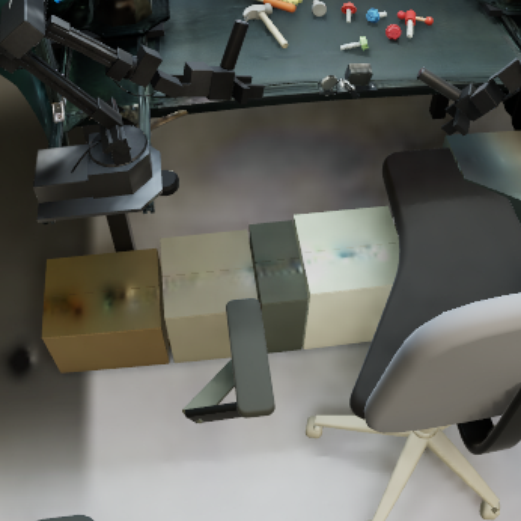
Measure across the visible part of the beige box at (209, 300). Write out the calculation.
Physical span ≈ 34.2 cm
Edge pixels: (203, 233), (216, 359)
Span in the image = √((216 − 203)² + (359 − 233)²) = 127 px
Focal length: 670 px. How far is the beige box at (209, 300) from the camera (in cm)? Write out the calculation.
Depth = focal length × physical span / span in the image = 670 × 34.2 / 127 = 180.4 cm
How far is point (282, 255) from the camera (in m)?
1.672
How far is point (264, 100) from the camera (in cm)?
129.9
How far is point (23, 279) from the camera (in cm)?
198.8
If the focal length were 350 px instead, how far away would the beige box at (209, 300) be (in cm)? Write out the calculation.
Depth = focal length × physical span / span in the image = 350 × 34.2 / 127 = 94.3 cm
